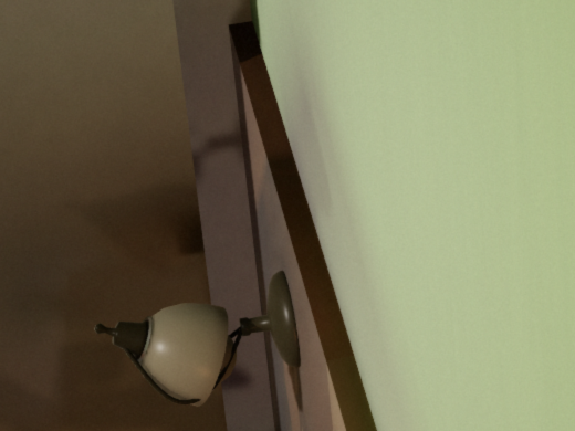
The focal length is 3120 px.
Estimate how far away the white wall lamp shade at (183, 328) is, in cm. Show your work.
True size ≈ 10.6 cm
Endpoints: (140, 373), (208, 303)
Size in pixels = sqrt((208 - 140)^2 + (373 - 303)^2) = 98 px
Distance = focal length * true size / size in pixels = 3120 * 10.6 / 98 = 337.5 cm
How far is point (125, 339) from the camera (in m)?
3.37
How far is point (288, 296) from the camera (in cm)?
337.0
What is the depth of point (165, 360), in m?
3.36
